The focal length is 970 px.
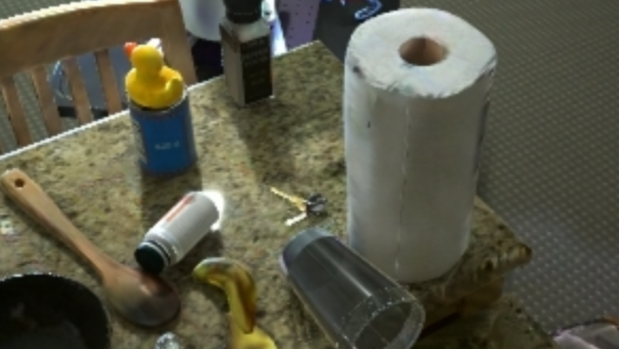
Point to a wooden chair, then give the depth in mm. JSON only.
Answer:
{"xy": [32, 30], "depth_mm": 1377}

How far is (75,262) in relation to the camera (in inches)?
45.62

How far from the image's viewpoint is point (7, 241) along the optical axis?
118.5cm

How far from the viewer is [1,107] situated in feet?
9.308

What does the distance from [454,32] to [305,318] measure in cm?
35.6

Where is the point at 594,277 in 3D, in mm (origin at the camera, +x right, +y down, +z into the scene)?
(703, 253, 2345)

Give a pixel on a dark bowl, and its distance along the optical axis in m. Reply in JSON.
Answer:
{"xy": [43, 341], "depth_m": 1.070}

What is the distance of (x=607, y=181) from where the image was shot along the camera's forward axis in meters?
2.584

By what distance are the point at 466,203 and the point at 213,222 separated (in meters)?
0.307

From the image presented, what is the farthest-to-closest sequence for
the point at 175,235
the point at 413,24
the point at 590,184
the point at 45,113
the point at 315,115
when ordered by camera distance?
the point at 590,184 → the point at 45,113 → the point at 315,115 → the point at 175,235 → the point at 413,24

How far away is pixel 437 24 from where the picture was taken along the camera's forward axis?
1.015m

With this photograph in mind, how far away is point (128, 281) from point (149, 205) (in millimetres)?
138

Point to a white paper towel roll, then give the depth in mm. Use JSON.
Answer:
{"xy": [422, 209], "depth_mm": 1037}

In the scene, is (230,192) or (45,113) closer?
(230,192)

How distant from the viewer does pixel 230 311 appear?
1.101m

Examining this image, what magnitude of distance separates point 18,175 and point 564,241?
157.4 cm

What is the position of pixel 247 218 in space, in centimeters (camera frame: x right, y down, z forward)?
(-7.5, 5.4, 120.6)

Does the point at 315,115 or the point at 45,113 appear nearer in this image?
the point at 315,115

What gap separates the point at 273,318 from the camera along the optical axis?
1094 millimetres

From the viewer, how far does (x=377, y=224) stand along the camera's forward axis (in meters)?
1.069
